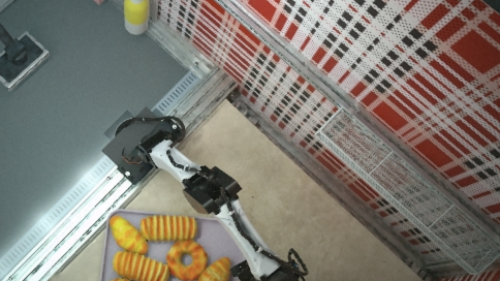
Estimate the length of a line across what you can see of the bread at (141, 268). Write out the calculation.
Physical size ~ 15.0 cm
Edges: (112, 260), (169, 276)
Apparent size = sqrt((169 - 112)**2 + (276 - 260)**2) = 59 px
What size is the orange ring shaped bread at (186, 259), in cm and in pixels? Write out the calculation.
Physical size ~ 10.3 cm
Edges: (170, 248), (203, 271)
Apparent size = sqrt((203 - 170)**2 + (271 - 248)**2) = 40 px
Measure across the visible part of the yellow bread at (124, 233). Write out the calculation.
Physical size ~ 12.5 cm
Edges: (110, 219), (144, 253)
Apparent size = sqrt((144 - 110)**2 + (253 - 219)**2) = 48 px
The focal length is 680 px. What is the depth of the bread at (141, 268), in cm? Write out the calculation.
Distance = focal length * physical size / apparent size = 680 * 15.0 / 59 = 172.9 cm
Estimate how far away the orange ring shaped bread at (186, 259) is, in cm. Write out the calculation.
Distance = focal length * physical size / apparent size = 680 * 10.3 / 40 = 175.1 cm
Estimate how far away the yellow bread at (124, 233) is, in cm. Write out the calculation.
Distance = focal length * physical size / apparent size = 680 * 12.5 / 48 = 177.1 cm
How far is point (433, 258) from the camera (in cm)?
183.6
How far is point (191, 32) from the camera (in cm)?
188.6
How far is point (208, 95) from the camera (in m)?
1.92
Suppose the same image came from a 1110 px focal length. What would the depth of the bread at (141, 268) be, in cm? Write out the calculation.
Distance = focal length * physical size / apparent size = 1110 * 15.0 / 59 = 282.2 cm
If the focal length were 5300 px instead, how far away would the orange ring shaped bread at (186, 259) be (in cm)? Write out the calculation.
Distance = focal length * physical size / apparent size = 5300 * 10.3 / 40 = 1364.8 cm
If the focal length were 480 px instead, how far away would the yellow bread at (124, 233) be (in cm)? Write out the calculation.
Distance = focal length * physical size / apparent size = 480 * 12.5 / 48 = 125.0 cm
